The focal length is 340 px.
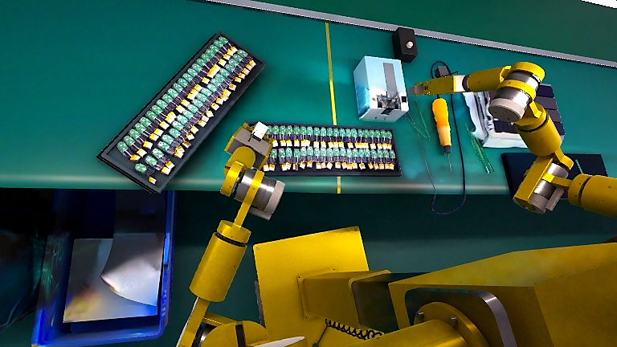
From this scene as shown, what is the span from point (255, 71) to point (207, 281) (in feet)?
2.093

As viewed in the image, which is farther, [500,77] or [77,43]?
[77,43]

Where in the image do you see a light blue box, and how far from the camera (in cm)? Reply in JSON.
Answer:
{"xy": [381, 97], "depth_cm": 104.8}

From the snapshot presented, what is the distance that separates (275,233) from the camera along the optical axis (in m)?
1.755

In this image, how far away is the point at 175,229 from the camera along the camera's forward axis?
1611mm

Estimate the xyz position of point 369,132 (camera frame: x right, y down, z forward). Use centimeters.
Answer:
(19.3, -12.9, 107.5)

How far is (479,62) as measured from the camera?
52.54 inches

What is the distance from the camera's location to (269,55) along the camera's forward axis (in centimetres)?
107.9

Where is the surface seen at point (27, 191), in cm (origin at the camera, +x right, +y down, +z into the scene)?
(-108.4, 7.0, 130.7)

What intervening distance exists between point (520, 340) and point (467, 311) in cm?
5.7

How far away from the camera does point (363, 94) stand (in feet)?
3.516

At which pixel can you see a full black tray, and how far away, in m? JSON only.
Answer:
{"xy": [214, 120], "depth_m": 0.918}

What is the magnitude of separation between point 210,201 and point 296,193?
0.456m

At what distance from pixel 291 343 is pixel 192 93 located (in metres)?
0.754

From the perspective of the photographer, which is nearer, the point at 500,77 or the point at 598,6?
the point at 500,77

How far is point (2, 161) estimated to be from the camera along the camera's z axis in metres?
0.794

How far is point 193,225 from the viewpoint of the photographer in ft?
5.433

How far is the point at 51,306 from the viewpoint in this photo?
1.222 meters

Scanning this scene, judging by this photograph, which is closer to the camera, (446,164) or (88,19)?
(88,19)
